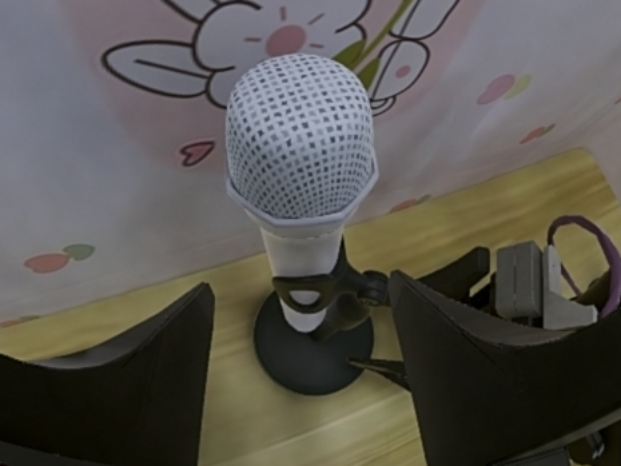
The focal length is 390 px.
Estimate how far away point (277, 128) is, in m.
0.093
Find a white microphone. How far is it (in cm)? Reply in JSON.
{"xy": [291, 102], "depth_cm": 9.5}
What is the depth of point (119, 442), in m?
0.068
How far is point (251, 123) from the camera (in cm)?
9.4
